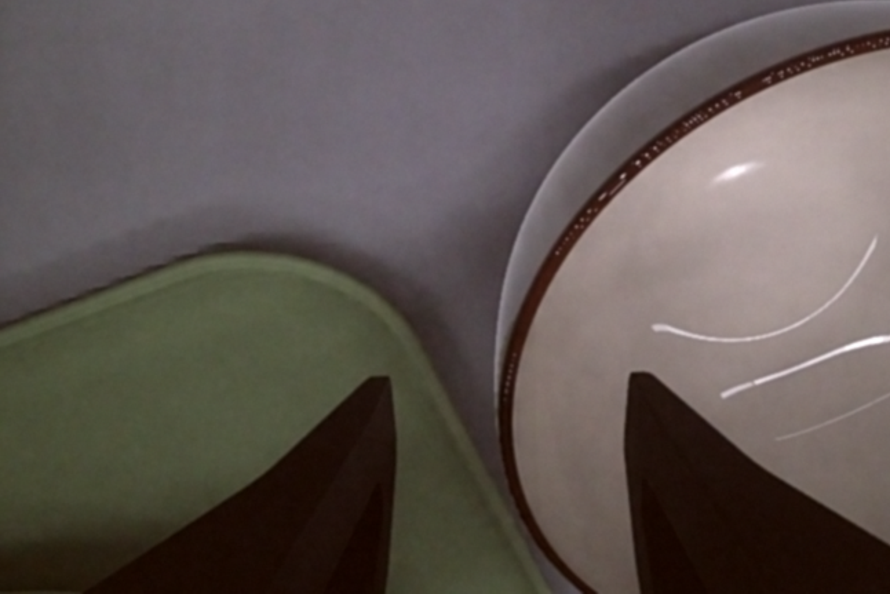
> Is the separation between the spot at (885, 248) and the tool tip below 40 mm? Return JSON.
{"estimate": false}
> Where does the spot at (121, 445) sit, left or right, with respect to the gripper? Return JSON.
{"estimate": "left"}
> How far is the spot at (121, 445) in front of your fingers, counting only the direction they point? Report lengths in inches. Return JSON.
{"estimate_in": 2.0}
